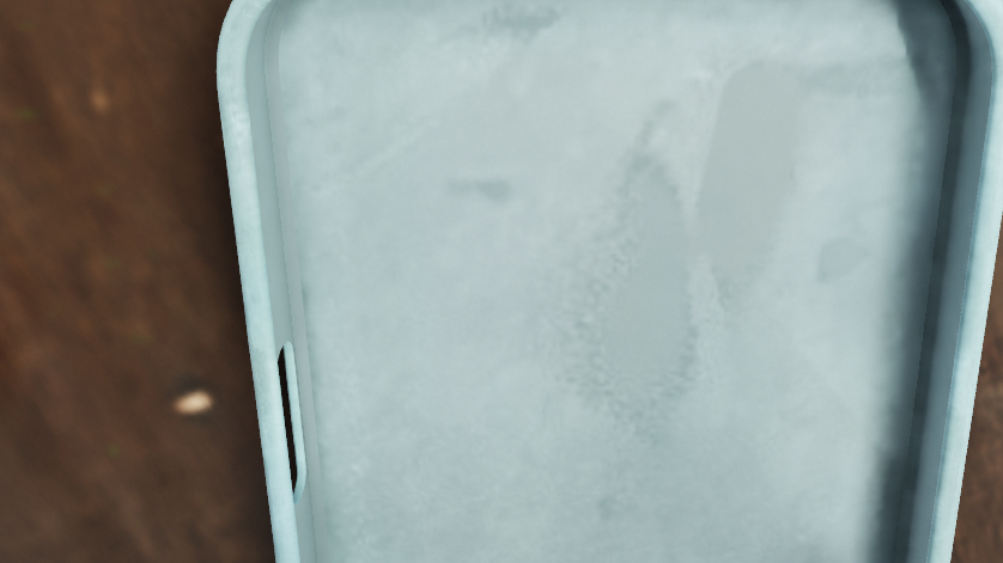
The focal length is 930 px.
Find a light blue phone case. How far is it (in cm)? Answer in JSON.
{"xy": [752, 398], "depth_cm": 10.8}
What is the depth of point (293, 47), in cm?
9.4
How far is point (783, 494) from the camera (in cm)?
11.2
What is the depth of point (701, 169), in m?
0.10
